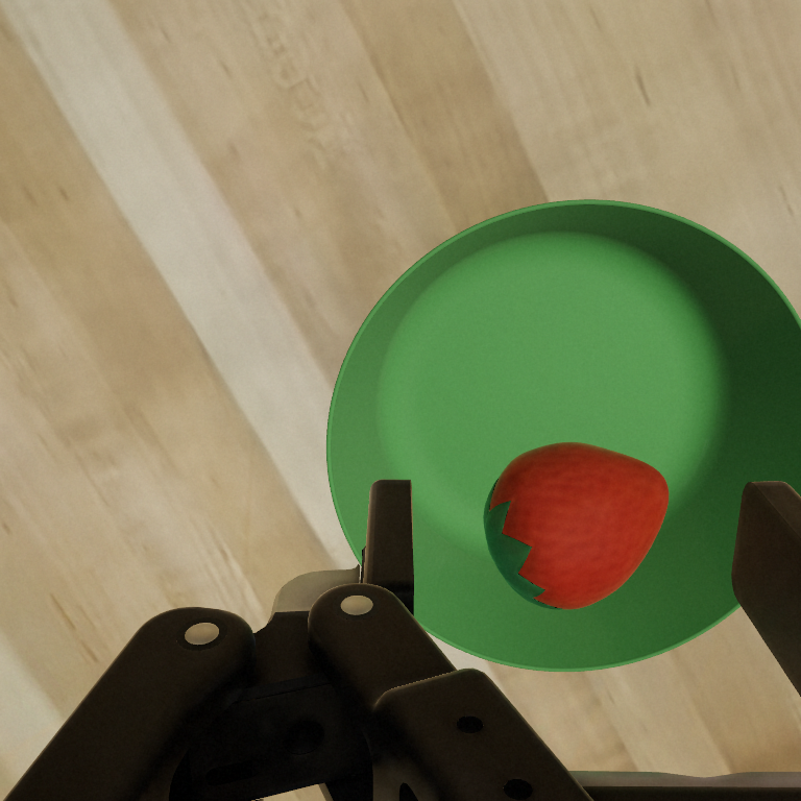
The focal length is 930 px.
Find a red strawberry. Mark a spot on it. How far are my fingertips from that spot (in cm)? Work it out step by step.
Where the fingertips would meet: pixel (570, 519), depth ~ 16.5 cm
Red strawberry: pixel (569, 559), depth ~ 23.1 cm
Ahead = object depth - fingertip depth = 23.1 - 16.5 = 6.6 cm
Right of the fingertips ~ 1.2 cm
Down from the fingertips ~ 1.8 cm
Distance = sqrt(ahead**2 + right**2 + down**2) = sqrt(6.6**2 + 1.2**2 + 1.8**2) = 6.9 cm
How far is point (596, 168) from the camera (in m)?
0.252
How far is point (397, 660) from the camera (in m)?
0.104
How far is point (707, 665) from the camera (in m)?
0.295
